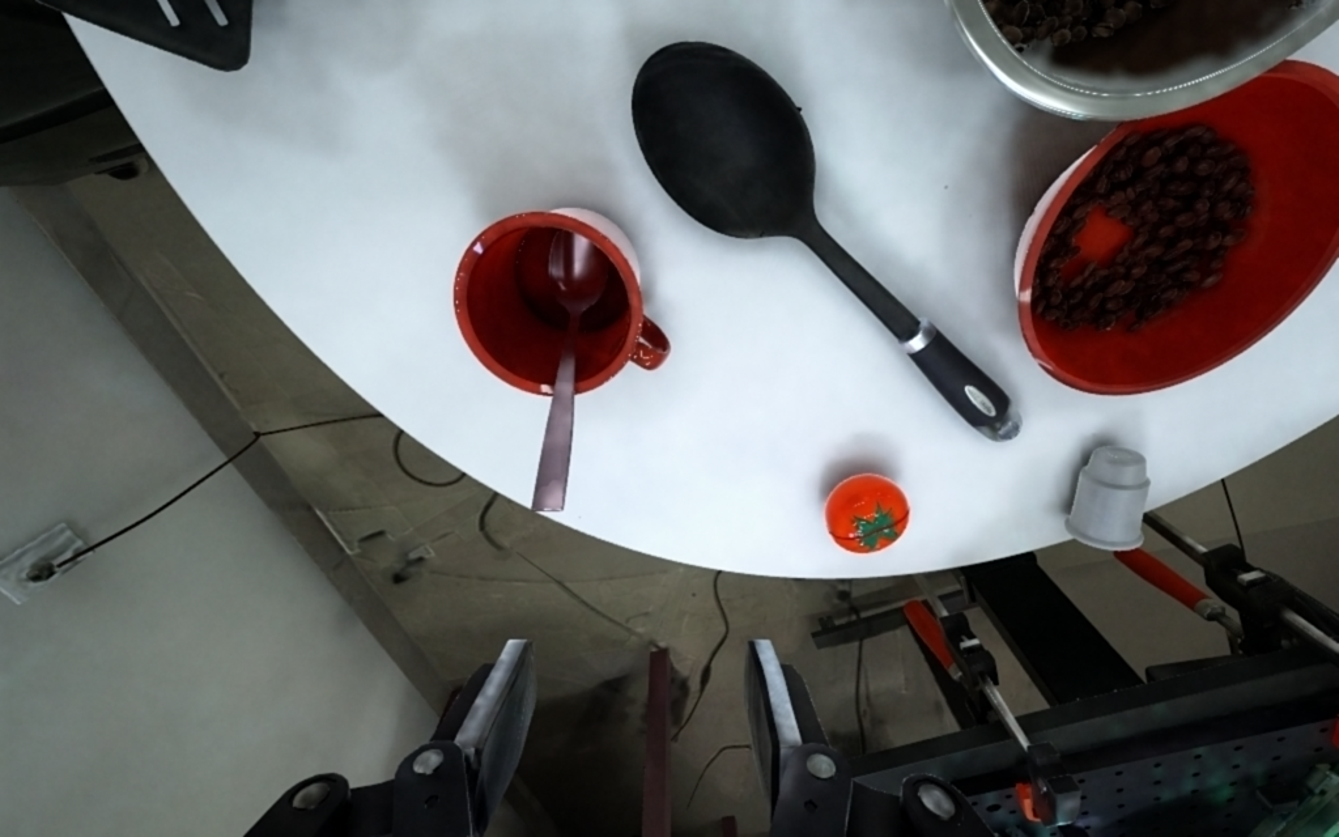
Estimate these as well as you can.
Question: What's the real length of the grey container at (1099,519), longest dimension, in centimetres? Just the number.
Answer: 7.7

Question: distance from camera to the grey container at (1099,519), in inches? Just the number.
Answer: 14.4

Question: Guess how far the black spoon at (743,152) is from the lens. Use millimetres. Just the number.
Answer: 279

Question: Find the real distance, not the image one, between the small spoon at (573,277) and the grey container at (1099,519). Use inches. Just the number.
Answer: 16.2

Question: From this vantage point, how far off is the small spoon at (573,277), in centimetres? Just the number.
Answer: 29.6

